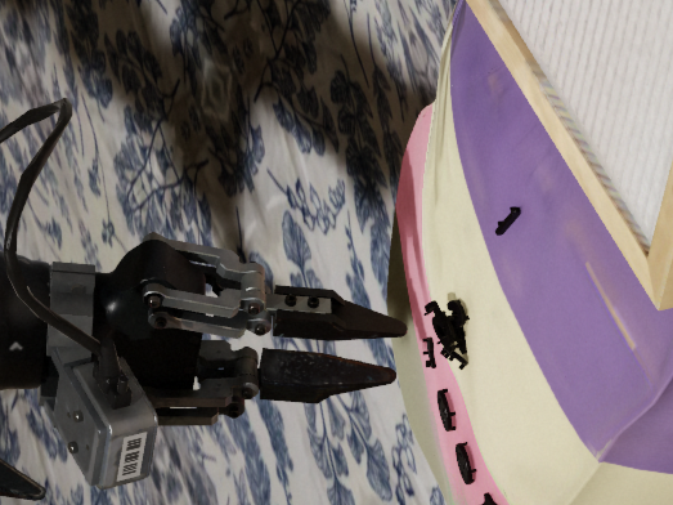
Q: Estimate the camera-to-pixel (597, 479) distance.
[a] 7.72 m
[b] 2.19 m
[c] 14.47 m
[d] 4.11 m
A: [b]
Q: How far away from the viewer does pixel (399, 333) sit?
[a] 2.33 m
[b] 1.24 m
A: [a]
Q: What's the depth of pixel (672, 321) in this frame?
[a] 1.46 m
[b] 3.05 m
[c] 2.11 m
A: [c]
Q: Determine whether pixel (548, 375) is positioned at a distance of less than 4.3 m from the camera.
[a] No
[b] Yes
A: [b]
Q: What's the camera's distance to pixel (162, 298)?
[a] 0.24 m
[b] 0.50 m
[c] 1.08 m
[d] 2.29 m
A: [d]
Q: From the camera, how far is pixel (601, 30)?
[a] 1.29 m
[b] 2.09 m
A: [b]
